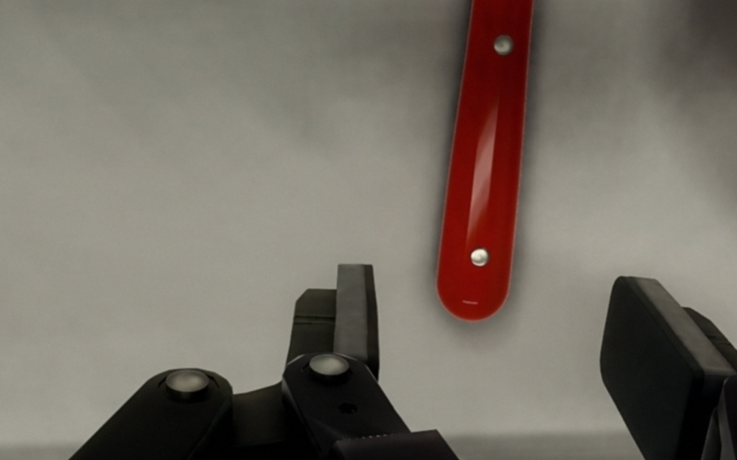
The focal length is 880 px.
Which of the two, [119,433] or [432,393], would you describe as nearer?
[119,433]

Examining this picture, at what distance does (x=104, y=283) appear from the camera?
22.3 cm

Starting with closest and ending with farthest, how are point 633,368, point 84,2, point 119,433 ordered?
point 119,433 < point 633,368 < point 84,2

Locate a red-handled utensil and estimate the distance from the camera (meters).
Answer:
[466,232], 0.213 meters

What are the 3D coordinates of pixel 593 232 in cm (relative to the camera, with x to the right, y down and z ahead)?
(5.7, 0.0, 22.6)

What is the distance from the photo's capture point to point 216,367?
227mm

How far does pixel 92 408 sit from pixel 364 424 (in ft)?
0.467

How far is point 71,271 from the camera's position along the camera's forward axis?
22.3cm

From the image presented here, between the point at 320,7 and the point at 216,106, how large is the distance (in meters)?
0.036

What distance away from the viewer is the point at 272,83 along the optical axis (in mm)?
218

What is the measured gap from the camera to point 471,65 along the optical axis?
0.210 metres

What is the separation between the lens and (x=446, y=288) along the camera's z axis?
0.216m

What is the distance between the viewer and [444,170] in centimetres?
22.3

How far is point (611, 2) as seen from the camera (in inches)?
8.61

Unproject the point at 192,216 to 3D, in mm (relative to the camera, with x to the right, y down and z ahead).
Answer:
(-45, -3, 222)

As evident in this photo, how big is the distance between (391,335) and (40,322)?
3.58 inches

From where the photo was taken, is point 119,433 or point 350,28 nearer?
point 119,433

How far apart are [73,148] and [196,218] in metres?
0.036
